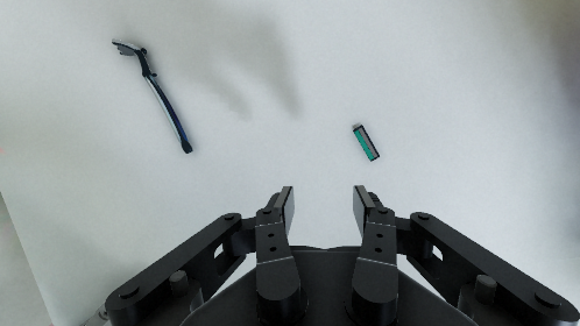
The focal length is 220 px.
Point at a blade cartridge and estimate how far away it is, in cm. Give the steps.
Pixel: (373, 153)
Edges: (357, 127), (375, 159)
Apparent span = sqrt((375 - 357)**2 + (159 - 127)**2) = 37 px
Physical span ~ 3.9 cm
Distance = focal length * physical span / apparent span = 220 * 3.9 / 37 = 23.2 cm
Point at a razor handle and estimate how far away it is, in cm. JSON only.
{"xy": [167, 108], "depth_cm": 22.4}
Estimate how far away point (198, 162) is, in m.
0.25
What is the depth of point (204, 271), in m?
0.09
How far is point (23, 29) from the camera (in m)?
0.23
